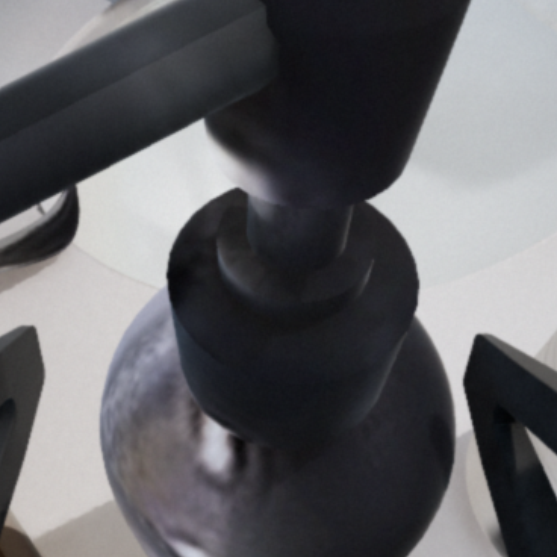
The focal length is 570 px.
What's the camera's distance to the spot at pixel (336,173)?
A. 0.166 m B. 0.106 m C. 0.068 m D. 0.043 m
D
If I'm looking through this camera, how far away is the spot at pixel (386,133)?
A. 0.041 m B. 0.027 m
A
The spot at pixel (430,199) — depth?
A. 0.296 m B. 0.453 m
B
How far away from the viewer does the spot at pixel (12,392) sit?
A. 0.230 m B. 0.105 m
B
